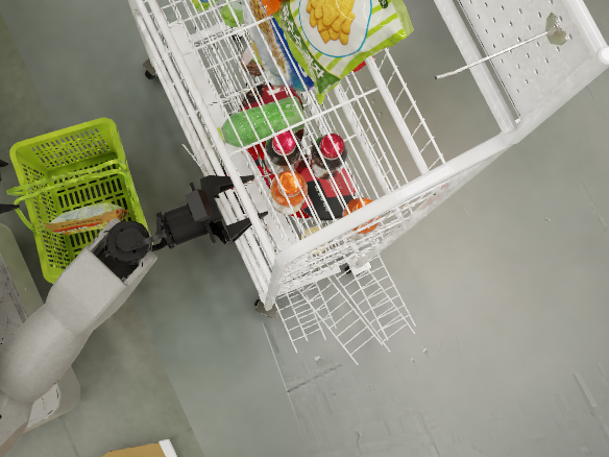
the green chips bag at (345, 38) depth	101 centimetres
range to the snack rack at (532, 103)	73 centimetres
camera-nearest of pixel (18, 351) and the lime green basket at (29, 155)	Pixel (18, 351)
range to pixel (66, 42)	206 centimetres
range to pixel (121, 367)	194 centimetres
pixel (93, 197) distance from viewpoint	200 centimetres
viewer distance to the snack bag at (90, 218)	179 centimetres
